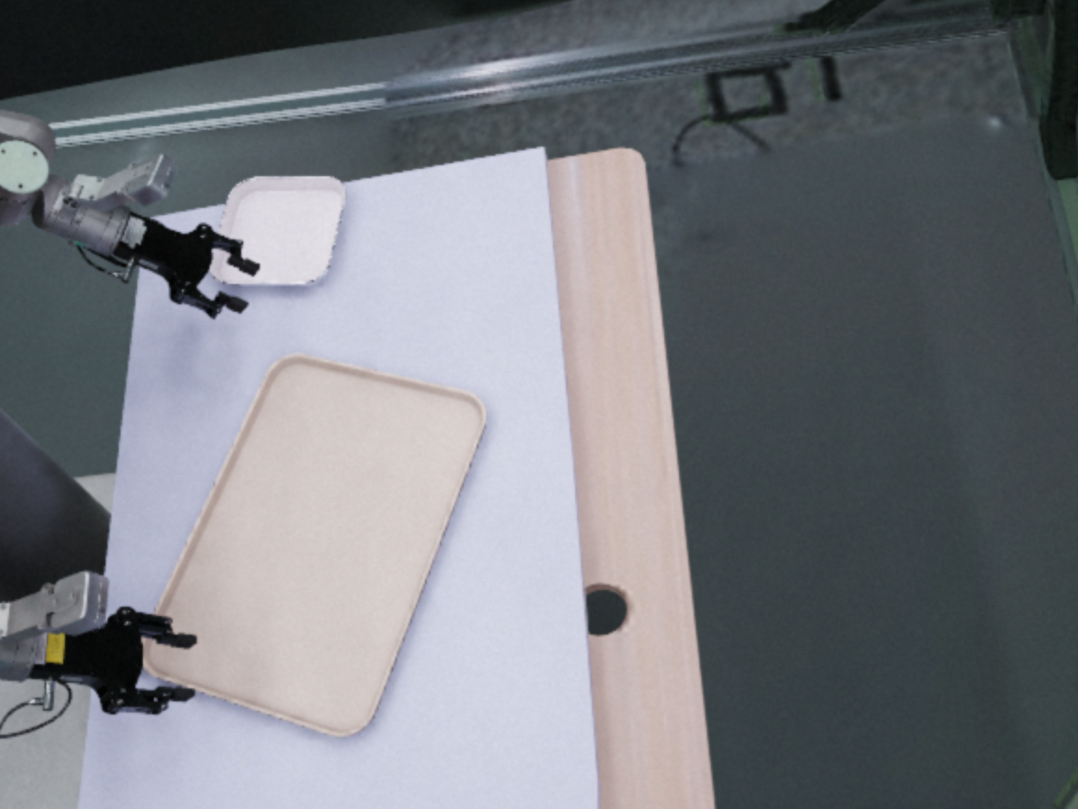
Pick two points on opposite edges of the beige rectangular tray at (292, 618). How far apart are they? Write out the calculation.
True size ≈ 37.5 cm
Edges: (246, 708), (376, 369)
Apparent size = √((376 - 246)² + (708 - 369)²) = 363 px
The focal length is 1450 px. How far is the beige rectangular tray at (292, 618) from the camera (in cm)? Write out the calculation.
Distance from the camera = focal length · true size / apparent size = 1450 · 37.5 / 363 = 149.8 cm
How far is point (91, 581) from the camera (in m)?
1.149
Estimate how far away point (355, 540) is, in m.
1.465
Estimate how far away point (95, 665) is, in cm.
125.8
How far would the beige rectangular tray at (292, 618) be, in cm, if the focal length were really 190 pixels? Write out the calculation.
Distance from the camera = focal length · true size / apparent size = 190 · 37.5 / 363 = 19.6 cm
